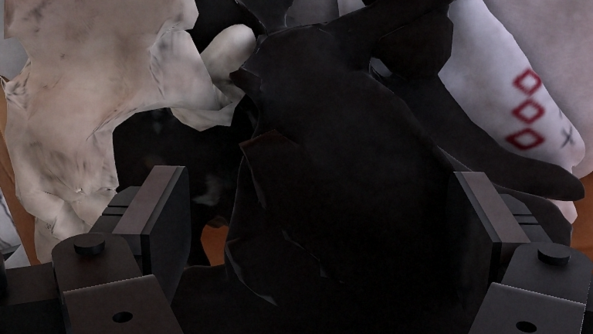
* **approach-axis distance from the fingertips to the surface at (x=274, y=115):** 1.8 cm.
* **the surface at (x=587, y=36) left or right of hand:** Right.
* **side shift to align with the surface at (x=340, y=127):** 0.5 cm right.
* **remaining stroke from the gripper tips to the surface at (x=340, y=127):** 1.6 cm.
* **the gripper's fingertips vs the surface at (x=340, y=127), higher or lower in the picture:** Lower.
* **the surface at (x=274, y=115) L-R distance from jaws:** 1.0 cm left.
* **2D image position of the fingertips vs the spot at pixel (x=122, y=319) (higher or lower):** Higher.
